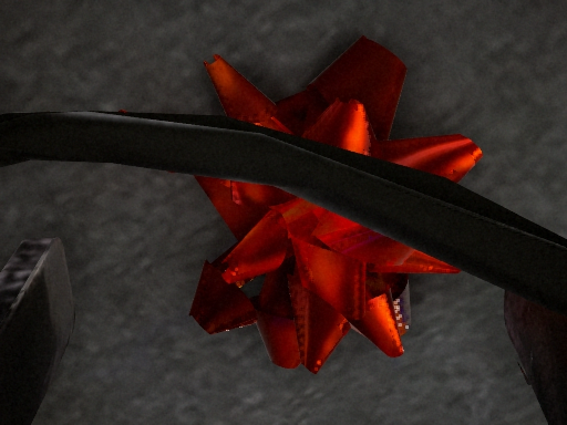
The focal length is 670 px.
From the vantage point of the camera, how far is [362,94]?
0.13m

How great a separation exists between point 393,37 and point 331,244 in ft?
0.14

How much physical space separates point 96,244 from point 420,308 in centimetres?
7.7

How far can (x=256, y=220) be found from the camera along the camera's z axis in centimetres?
14.7

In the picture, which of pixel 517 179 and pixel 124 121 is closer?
pixel 124 121

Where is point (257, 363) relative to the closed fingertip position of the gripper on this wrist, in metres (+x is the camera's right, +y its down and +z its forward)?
(-0.007, 0.029, 0.026)

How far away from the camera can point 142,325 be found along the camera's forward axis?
161 mm

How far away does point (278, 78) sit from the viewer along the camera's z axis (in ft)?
0.44

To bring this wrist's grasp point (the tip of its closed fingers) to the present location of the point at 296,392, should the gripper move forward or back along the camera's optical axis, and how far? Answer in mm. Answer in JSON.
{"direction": "forward", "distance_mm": 31}

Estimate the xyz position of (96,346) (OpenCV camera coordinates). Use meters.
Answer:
(-0.046, 0.033, 0.164)

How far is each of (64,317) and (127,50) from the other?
0.05 meters

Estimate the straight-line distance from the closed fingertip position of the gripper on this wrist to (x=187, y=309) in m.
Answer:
0.03

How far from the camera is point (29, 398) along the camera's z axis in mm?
111

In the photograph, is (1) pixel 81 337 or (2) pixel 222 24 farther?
(1) pixel 81 337

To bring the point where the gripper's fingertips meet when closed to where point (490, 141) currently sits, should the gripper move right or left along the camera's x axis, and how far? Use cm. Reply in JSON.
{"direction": "right", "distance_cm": 4.3}

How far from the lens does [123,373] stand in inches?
6.61

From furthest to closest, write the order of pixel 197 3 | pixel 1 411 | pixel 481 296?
pixel 481 296 → pixel 197 3 → pixel 1 411

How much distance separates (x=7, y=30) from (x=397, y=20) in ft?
0.25

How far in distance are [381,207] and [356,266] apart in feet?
0.25

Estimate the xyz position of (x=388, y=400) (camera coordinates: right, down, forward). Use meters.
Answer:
(0.027, 0.049, 0.175)

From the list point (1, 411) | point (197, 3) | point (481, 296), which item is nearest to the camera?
point (1, 411)

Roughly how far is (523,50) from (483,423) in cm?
9.9

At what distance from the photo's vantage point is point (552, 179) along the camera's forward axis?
5.69 inches

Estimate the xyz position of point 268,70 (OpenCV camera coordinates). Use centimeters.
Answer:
(-0.3, -2.8, 13.3)

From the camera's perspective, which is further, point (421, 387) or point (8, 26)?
point (421, 387)

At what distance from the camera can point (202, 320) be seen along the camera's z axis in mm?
129

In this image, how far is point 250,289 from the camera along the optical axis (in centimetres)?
15.7
